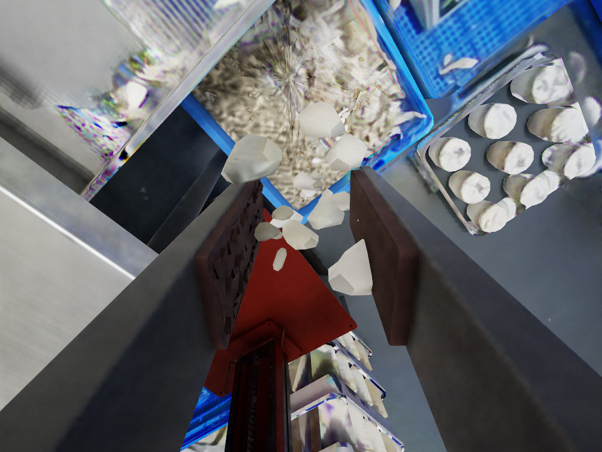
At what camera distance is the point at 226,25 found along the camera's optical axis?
1.008 feet

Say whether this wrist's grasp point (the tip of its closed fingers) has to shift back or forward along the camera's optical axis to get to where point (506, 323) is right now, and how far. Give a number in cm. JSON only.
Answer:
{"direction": "back", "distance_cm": 6.9}

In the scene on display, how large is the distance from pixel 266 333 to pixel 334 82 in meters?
0.71

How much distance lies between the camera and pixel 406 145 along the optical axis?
686 millimetres

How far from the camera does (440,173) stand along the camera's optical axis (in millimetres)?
996

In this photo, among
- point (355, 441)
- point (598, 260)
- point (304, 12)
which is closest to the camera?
point (304, 12)

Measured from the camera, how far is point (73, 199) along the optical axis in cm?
23.0

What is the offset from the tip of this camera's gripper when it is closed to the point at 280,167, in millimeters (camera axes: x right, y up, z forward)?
(-54, 136, 619)

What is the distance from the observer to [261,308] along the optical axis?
85.9 cm

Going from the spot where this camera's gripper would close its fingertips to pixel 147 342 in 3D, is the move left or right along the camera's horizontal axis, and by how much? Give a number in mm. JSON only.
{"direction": "left", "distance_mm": 19}

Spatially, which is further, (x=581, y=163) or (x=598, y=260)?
(x=598, y=260)

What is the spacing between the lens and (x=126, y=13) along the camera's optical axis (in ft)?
0.98

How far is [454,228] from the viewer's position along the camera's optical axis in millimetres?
1103

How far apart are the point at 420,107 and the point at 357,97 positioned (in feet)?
0.48

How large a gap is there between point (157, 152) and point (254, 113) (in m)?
0.42

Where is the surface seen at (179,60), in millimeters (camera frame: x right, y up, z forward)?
(-135, 183, 322)

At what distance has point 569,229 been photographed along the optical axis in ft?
3.77

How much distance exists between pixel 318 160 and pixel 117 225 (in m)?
0.18

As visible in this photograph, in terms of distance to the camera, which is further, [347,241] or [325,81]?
[347,241]

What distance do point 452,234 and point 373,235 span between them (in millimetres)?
1197

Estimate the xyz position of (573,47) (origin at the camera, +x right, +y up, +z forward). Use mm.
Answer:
(795, 521, 847)

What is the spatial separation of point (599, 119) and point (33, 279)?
1.45 metres

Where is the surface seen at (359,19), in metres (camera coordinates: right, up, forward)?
(0.121, 0.425, 0.598)

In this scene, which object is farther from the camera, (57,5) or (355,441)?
(355,441)

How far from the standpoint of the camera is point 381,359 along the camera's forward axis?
55.84 inches

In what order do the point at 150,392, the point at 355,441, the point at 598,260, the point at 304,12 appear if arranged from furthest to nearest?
the point at 598,260 → the point at 355,441 → the point at 304,12 → the point at 150,392

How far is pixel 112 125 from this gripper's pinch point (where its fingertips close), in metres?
0.36
